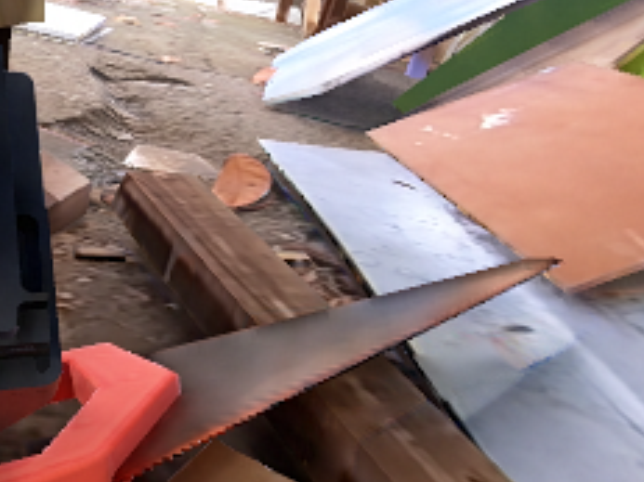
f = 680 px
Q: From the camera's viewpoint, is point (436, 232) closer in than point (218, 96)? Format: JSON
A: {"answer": true}
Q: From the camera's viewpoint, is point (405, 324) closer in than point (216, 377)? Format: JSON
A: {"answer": false}
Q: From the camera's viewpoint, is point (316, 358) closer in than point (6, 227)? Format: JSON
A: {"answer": false}
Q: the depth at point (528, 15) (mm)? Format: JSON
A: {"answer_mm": 1357}
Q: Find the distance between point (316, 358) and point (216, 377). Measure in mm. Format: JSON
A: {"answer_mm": 46}
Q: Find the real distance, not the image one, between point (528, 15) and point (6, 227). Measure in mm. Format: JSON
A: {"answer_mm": 1346}
